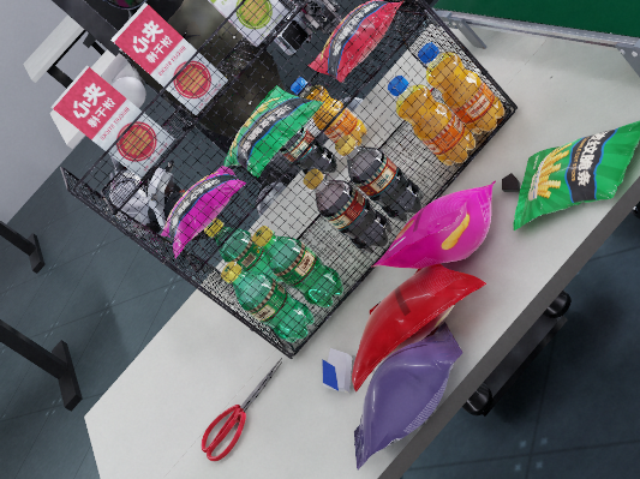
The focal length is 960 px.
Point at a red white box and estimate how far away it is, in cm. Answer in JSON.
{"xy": [81, 108], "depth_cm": 119.8}
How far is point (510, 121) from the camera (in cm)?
140.6
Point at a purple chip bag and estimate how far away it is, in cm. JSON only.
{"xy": [419, 375], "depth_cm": 106.7}
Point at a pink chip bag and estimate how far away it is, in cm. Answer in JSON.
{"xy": [460, 213], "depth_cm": 115.7}
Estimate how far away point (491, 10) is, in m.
1.513
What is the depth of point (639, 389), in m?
1.965
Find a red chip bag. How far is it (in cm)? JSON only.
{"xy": [422, 294], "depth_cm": 117.2}
